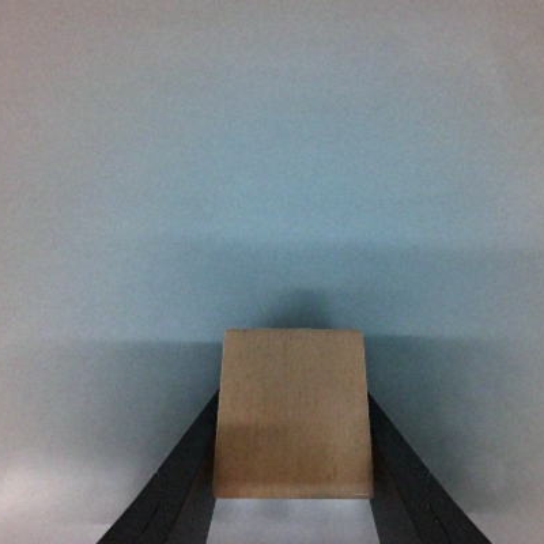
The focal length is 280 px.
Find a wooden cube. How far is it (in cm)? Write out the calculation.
Pixel: (305, 403)
Endpoints: (217, 413), (368, 413)
Apparent span = 368 − 217 = 151 px
Physical span ≈ 4.4 cm
Distance from the camera = focal length × physical span / apparent span = 280 × 4.4 / 151 = 8.2 cm
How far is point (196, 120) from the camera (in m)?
0.164
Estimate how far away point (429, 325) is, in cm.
13.8
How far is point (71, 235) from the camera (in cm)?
14.5
